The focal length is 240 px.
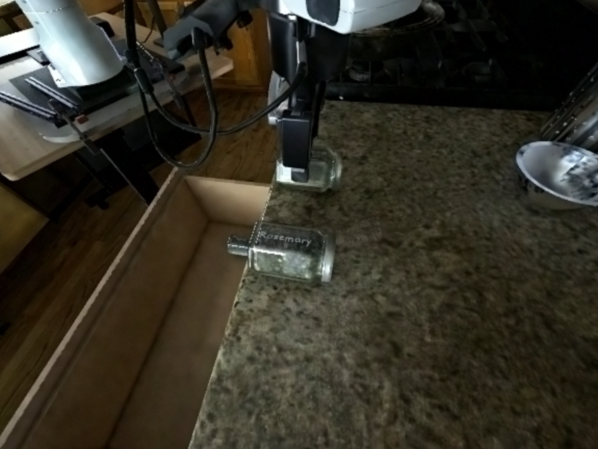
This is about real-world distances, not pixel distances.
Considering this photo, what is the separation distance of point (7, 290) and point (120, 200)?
711 mm

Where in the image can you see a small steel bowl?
(570,167)

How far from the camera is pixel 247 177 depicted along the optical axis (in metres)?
1.681

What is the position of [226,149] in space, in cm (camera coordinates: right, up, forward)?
(-57.3, 58.7, 185.6)

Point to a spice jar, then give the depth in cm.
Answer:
(288, 241), 25.1 cm

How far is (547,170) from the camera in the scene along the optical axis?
1.185ft

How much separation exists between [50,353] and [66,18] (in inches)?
52.64

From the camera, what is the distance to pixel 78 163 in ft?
4.939

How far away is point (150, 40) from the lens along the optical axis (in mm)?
926

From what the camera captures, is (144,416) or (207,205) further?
(207,205)

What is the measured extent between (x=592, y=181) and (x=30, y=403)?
2.904 feet

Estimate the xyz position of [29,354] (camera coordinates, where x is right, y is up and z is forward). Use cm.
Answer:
(-123.3, -59.2, 107.2)

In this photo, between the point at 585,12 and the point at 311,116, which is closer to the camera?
the point at 311,116

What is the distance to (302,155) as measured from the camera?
243 millimetres

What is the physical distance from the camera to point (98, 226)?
4.819 ft

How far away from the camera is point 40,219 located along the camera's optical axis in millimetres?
1311

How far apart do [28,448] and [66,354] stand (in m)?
0.132

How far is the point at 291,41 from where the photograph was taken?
19.5cm

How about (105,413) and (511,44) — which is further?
(511,44)
